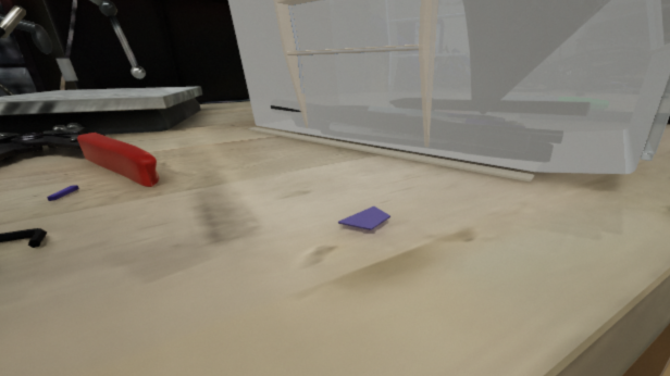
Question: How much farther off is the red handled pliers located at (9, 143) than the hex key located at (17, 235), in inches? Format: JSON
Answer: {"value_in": 4.5}

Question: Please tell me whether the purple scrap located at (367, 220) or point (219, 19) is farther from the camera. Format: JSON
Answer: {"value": "point (219, 19)"}

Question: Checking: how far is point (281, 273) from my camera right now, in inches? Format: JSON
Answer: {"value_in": 3.3}

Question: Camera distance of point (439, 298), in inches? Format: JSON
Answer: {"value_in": 2.8}

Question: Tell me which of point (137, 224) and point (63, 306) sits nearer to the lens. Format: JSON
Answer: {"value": "point (63, 306)"}

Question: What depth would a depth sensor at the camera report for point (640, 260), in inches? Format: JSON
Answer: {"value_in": 3.0}

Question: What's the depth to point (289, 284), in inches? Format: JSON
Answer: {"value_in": 3.1}

